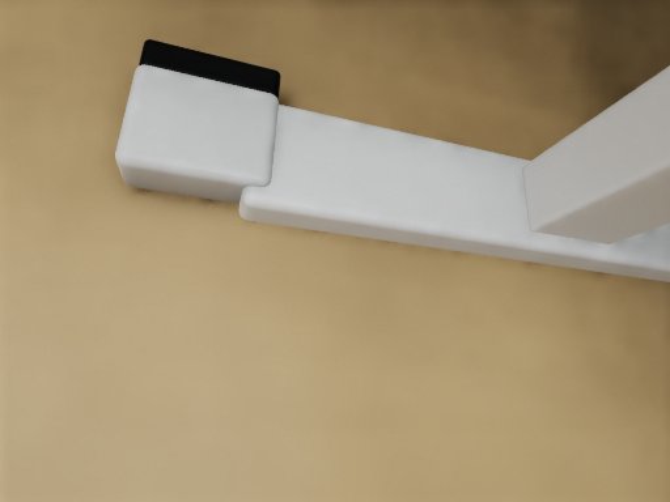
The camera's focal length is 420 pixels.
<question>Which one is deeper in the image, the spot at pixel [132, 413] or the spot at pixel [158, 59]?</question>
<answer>The spot at pixel [158, 59] lies farther out.</answer>
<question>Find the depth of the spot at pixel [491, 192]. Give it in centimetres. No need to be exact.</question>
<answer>Looks like 28 cm.</answer>
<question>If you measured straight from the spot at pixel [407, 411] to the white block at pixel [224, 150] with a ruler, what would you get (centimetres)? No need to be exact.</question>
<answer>Approximately 18 cm.</answer>
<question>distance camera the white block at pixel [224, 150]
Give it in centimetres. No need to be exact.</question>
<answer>The camera is 23 cm from the white block at pixel [224, 150].</answer>
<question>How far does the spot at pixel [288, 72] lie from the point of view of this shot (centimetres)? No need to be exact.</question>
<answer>The depth is 30 cm.</answer>
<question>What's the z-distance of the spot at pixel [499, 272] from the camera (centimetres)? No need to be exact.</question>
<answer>Approximately 30 cm.</answer>
